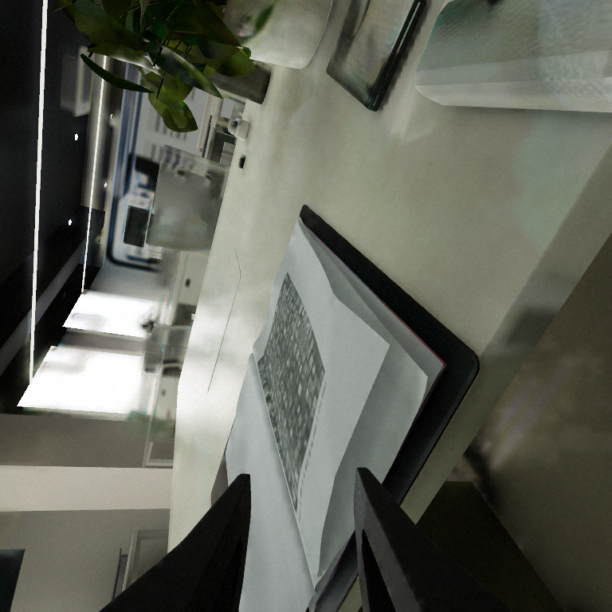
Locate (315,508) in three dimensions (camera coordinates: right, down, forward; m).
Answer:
(0.006, 0.127, 0.238)

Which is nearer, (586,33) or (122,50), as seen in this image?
(586,33)

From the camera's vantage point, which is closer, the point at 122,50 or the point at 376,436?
the point at 376,436

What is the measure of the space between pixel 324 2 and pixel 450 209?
1.405 ft

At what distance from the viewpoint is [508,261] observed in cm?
16.5

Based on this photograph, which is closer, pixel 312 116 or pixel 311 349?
pixel 311 349

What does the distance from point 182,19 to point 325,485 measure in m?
0.455

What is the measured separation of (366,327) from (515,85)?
0.397ft

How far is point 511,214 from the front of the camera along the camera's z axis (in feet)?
0.552

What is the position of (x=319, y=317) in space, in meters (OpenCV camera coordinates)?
(0.010, 0.009, 0.280)

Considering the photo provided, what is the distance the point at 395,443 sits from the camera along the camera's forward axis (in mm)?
199

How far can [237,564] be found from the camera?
90mm

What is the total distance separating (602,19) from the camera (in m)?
0.110

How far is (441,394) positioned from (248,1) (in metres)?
0.499

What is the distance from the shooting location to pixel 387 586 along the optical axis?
0.226 feet

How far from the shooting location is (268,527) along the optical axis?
0.357 m

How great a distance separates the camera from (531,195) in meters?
0.160
